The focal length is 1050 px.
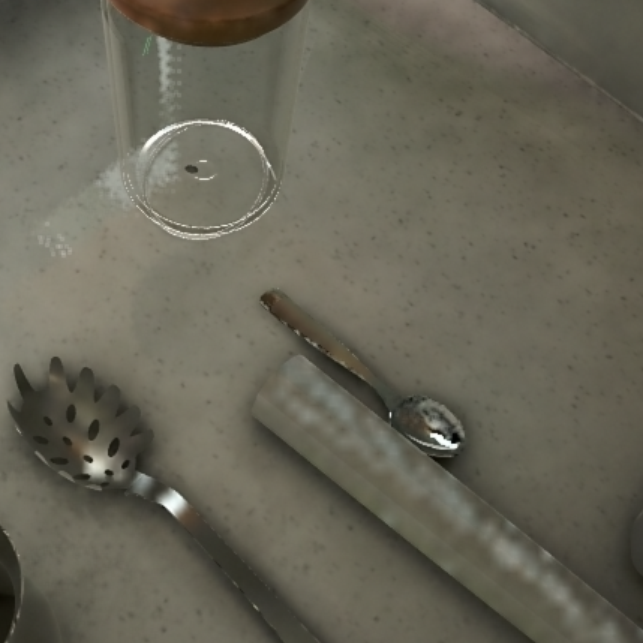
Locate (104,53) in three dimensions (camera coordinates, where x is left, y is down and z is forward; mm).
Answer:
(157, -194, 750)

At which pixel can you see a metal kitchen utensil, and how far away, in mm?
(57, 396), 610 mm

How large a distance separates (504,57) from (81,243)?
0.350 meters

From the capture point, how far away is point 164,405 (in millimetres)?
628

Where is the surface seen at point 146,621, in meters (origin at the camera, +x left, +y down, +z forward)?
(0.094, 0.160, 0.569)

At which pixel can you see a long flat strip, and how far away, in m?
(421,514), 0.574 m

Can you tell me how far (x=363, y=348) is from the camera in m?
0.660

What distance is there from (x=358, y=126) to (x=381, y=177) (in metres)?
0.046

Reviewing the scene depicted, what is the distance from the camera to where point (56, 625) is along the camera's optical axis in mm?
510

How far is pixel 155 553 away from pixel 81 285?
0.178 m

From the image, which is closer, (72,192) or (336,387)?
(336,387)

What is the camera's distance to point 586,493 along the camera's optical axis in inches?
24.76

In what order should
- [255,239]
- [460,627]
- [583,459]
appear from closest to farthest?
[460,627] → [583,459] → [255,239]

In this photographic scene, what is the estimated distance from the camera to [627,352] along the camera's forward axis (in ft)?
2.224

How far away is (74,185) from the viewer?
695 millimetres

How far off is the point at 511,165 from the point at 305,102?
15.5cm

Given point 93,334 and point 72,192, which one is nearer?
point 93,334

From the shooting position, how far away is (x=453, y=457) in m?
0.631

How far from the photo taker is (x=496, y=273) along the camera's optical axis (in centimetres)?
69.6
